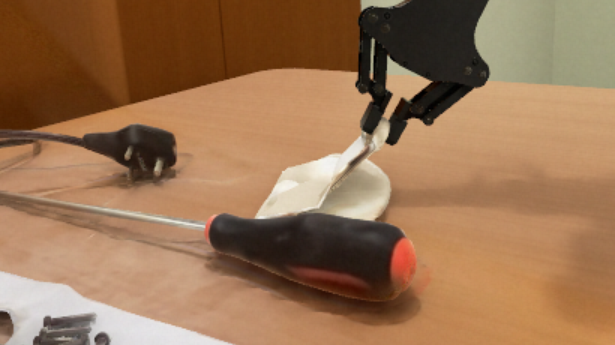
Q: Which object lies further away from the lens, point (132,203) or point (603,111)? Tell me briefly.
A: Point (603,111).
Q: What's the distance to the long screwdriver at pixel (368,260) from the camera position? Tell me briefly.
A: About 11.2 inches from the camera.
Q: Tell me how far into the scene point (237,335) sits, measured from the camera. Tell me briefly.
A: Close to 11.2 inches.
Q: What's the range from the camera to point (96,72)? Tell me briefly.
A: Looks like 31.1 inches.
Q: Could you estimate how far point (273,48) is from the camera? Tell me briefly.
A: About 41.5 inches.
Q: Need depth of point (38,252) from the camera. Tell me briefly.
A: 15.0 inches or so.
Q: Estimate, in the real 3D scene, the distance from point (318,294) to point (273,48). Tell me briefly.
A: Estimated: 31.0 inches.
